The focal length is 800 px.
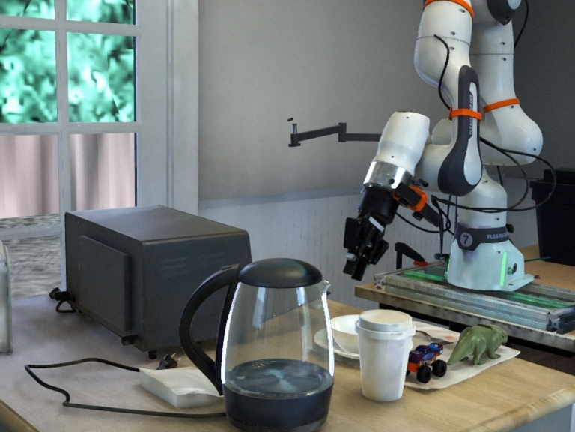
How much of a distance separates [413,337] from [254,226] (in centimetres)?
192.9

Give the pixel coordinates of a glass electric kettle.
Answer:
[264,388]

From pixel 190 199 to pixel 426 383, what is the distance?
1.99 m

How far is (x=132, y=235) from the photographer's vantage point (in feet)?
4.35

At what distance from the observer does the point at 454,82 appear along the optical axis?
1588 mm

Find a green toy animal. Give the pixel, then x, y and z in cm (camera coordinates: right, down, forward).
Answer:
[491, 337], at (34.5, 20.6, 135.3)

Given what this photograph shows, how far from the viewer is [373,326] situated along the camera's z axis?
1151mm

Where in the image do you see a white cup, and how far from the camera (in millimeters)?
(377, 371), 1163 millimeters

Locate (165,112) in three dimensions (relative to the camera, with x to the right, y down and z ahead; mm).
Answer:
(-462, -391, 3017)

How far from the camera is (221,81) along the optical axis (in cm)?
315.4

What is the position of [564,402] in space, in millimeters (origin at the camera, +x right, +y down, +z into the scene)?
(419, 282, 1212)

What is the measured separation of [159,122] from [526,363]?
6.462 feet

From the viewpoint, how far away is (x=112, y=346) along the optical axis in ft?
4.60

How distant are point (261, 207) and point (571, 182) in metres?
1.41

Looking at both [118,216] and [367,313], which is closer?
[367,313]

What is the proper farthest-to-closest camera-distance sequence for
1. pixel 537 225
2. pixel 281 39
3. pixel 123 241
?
pixel 281 39, pixel 537 225, pixel 123 241

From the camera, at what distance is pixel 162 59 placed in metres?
2.98

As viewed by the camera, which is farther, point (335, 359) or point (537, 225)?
point (537, 225)

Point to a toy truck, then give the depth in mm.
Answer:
[421,355], 1248 mm

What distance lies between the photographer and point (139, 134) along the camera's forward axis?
116.73 inches

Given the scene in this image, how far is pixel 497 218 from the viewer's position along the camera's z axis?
1.83 metres
